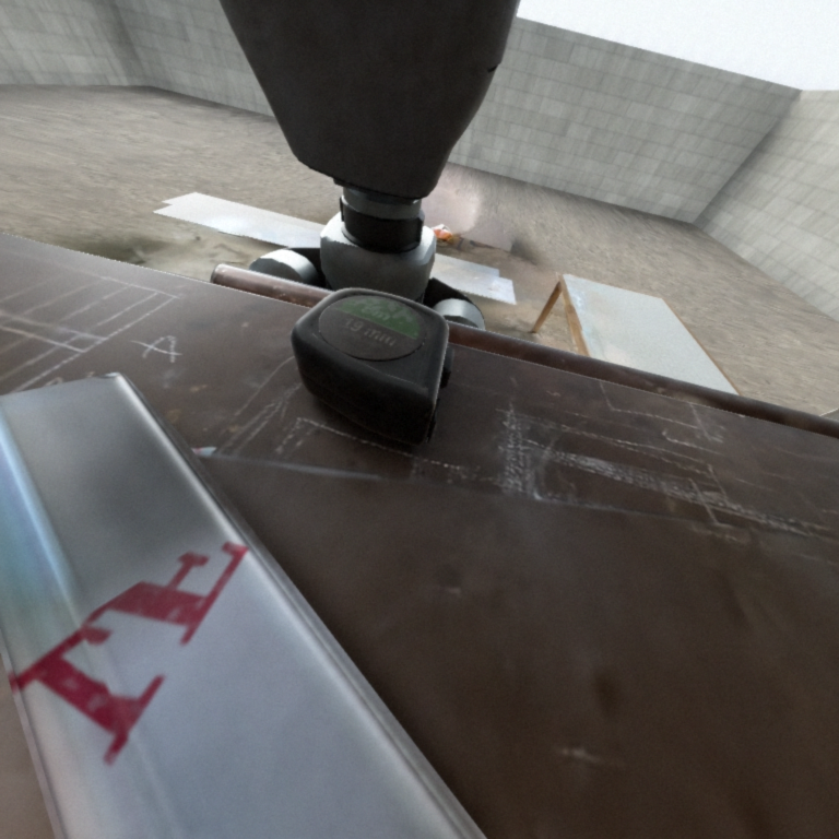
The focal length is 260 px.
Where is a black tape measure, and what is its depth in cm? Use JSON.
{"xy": [383, 355], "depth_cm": 11.3}
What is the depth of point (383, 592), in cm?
9.5
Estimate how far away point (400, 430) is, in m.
0.120
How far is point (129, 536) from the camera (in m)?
0.057
